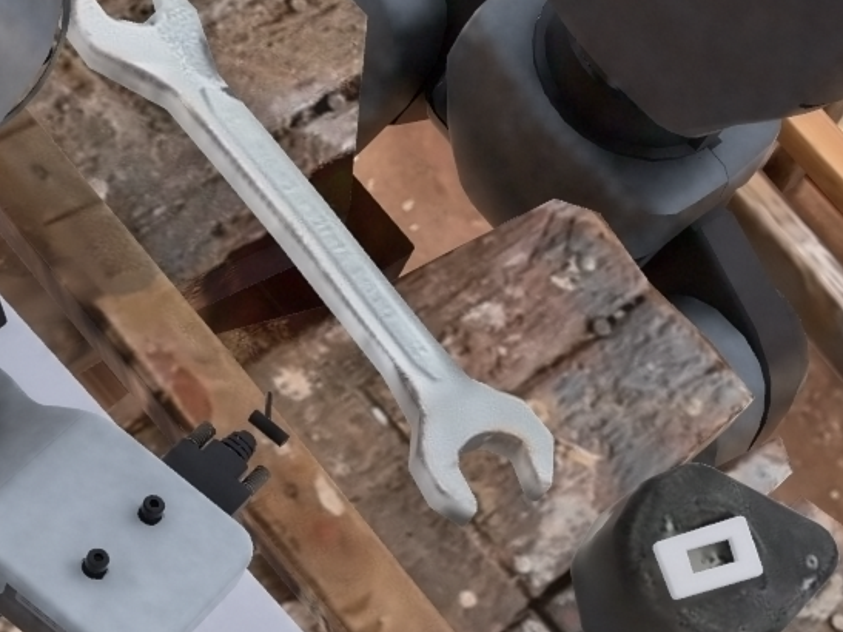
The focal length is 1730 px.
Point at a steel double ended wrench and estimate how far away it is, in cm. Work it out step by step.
Position in the image: (305, 235)
Opposite edges: (113, 17), (474, 450)
Apparent size = √((474 − 113)² + (450 − 17)²) = 564 px
True size ≈ 20.9 cm
Depth = focal length × true size / apparent size = 1730 × 20.9 / 564 = 64.1 cm
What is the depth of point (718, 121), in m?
0.643
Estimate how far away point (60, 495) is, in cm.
39.9
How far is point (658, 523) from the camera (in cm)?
59.5
